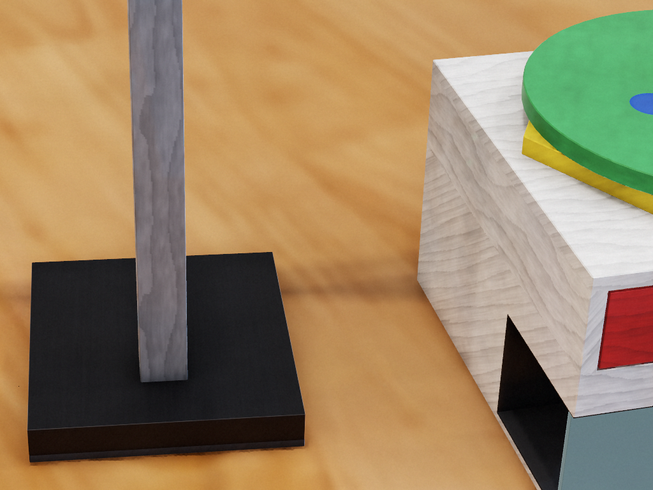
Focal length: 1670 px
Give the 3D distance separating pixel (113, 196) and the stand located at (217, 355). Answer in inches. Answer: 4.9
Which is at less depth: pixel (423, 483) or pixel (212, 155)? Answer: pixel (423, 483)
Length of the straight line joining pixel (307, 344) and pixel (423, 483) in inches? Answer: 3.0
